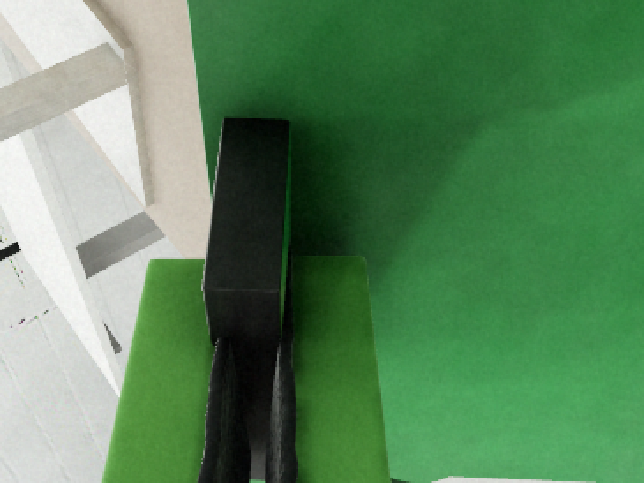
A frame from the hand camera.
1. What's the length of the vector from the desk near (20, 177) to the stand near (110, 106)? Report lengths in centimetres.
115.2
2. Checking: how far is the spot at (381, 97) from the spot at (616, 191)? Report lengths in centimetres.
2.6
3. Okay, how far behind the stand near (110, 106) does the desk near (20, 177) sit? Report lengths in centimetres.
105.8
